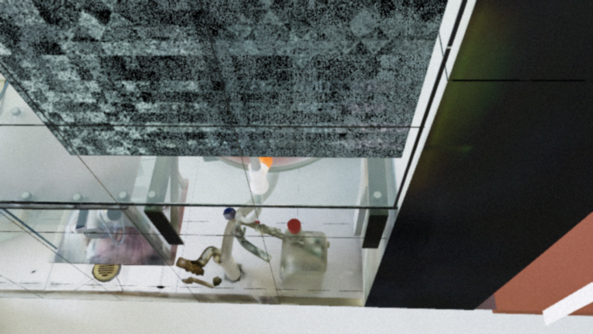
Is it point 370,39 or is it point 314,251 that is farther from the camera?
point 314,251

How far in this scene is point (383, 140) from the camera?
2.459 ft

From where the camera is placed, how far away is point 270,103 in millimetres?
677

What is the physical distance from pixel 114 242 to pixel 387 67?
1.048 metres

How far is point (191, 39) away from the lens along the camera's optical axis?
0.575 m

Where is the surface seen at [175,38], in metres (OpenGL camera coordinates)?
(-0.153, 0.163, -0.574)

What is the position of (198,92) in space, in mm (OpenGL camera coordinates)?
(-143, 109, -663)

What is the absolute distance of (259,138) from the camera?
757mm

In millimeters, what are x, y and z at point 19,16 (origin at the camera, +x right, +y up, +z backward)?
(-339, 184, -554)

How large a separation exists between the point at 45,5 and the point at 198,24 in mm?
180

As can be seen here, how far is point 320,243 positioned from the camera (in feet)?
4.921

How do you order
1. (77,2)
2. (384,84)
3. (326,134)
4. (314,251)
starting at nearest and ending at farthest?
(77,2) → (384,84) → (326,134) → (314,251)

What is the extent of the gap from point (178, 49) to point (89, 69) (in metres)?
0.140

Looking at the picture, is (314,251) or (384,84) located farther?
(314,251)

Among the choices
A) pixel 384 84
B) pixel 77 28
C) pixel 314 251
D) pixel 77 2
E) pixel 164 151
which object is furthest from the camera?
pixel 314 251

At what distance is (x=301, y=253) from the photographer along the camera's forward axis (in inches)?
58.46

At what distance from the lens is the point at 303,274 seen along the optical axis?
147.1 centimetres

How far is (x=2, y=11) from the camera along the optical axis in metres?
0.548

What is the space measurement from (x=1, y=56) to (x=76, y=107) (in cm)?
12.2

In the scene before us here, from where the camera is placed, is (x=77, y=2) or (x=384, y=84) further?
(x=384, y=84)

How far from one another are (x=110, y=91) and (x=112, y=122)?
0.080 m

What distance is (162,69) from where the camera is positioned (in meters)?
0.623

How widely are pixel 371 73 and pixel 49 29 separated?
41.9 centimetres
